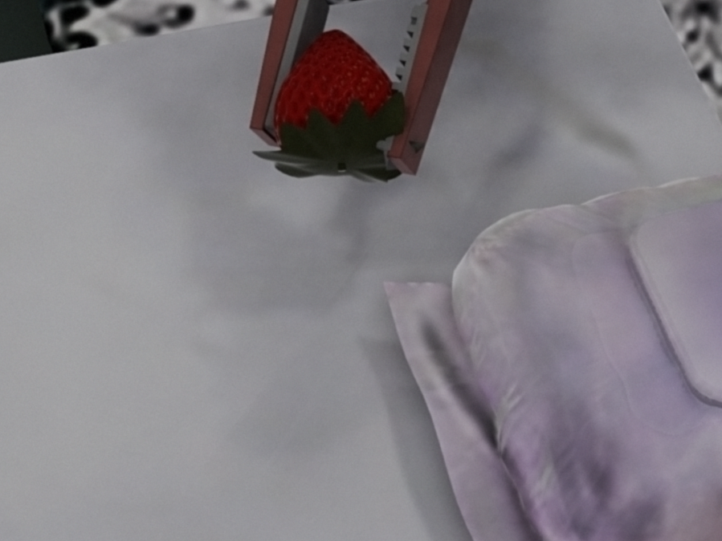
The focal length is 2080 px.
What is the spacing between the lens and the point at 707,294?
511 mm

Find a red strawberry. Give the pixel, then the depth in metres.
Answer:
(352, 108), 0.530 metres

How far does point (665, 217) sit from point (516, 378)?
0.187ft

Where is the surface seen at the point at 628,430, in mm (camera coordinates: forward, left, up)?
(492, -64, -38)

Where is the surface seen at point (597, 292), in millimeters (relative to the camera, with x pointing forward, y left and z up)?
(520, -59, -6)

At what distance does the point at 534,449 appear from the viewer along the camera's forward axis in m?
0.509

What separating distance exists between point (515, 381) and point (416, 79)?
0.280 feet

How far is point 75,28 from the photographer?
1.055 metres

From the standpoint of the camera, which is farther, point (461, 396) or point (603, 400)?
point (461, 396)

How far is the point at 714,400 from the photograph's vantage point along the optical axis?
0.495m

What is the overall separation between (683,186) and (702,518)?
100 mm

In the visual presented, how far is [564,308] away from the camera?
518mm

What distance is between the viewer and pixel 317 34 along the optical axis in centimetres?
56.7

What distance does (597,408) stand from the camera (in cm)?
49.9

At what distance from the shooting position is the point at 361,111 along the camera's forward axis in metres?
0.532

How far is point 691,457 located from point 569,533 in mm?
34

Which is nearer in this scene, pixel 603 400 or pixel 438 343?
pixel 603 400

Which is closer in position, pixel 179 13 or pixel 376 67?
pixel 376 67
